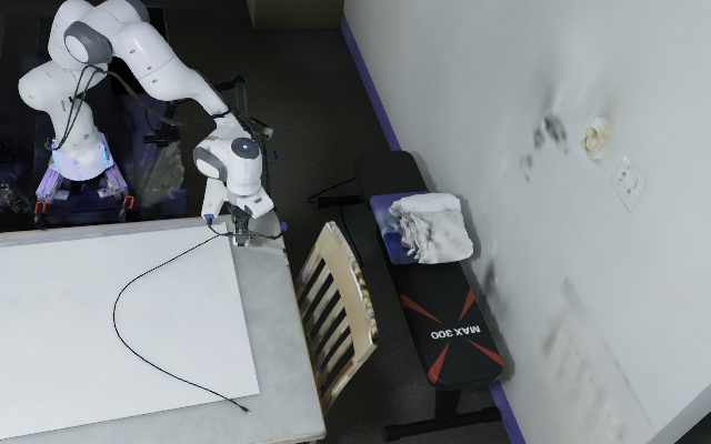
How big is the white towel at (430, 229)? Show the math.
True size ≈ 28.3 cm
Edge pixels: (420, 194), (441, 263)
Apparent size = √((441 − 420)² + (263 − 194)²) = 72 px
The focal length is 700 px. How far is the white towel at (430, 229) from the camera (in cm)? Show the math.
Distance from the camera = focal length × true size / apparent size = 700 × 28.3 / 72 = 275.1 cm
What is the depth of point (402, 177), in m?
2.91
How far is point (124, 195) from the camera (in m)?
2.18
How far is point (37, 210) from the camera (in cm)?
205.7
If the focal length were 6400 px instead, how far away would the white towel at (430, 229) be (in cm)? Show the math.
Distance from the camera = focal length × true size / apparent size = 6400 × 28.3 / 72 = 2515.6 cm
